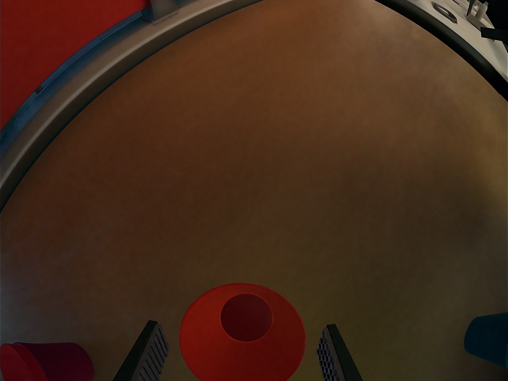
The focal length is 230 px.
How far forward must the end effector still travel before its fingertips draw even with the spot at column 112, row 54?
~242 mm
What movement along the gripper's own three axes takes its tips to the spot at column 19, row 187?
left by 394 mm / up by 50 mm / forward by 143 mm
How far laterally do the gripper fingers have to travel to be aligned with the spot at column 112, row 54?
left by 235 mm
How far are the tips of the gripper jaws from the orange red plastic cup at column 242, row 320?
~87 mm
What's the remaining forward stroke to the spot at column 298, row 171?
~152 mm
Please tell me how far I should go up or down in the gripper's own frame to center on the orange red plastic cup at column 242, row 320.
down by 60 mm
